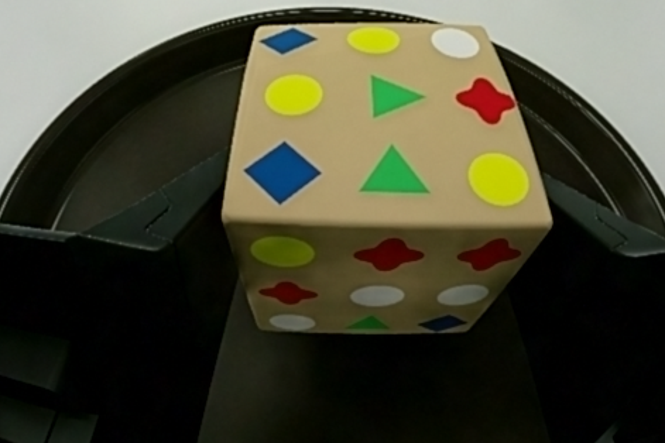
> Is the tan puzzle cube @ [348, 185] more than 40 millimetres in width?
yes
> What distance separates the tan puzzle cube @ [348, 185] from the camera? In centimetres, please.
about 7.5 centimetres
